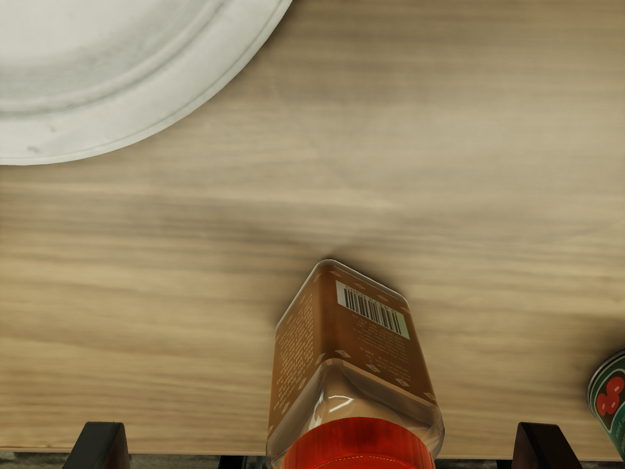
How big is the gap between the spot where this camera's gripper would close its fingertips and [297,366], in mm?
74

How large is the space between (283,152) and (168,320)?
0.285 ft

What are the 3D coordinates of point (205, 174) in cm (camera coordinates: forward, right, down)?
(24.0, -4.0, -2.2)

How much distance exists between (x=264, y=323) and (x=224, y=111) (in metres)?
0.09

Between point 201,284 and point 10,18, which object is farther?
point 201,284

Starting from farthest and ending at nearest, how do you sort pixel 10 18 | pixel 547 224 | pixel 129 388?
pixel 129 388
pixel 547 224
pixel 10 18

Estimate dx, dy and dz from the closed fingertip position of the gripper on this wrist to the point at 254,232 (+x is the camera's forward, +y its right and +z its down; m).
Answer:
(0.115, -0.025, -0.042)

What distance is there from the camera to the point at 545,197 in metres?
0.24

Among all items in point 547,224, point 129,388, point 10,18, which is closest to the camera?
point 10,18

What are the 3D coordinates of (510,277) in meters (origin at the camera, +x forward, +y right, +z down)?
(0.258, 0.080, 0.017)

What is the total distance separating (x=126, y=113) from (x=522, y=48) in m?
0.14

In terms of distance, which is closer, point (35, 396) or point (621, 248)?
point (621, 248)

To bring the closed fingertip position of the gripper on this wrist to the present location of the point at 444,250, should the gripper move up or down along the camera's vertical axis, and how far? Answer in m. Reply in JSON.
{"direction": "up", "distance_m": 0.035}

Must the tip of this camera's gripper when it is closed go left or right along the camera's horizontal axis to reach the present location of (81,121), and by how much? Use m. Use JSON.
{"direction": "left", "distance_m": 0.078}

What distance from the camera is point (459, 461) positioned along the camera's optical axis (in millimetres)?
1666

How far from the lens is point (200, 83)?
204 mm

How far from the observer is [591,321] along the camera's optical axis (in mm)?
266

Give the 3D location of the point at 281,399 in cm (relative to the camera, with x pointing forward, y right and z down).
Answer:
(20.7, -1.0, 5.4)

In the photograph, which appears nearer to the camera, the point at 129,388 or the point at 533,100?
the point at 533,100

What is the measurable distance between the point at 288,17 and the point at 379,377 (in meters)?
0.12

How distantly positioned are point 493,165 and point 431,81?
40mm

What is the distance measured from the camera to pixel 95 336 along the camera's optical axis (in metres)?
0.27

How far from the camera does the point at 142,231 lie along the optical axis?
249mm

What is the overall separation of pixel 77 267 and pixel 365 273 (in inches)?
4.54

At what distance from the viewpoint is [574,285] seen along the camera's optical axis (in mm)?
260

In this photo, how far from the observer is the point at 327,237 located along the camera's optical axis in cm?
25.1

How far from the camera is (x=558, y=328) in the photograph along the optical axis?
0.27m
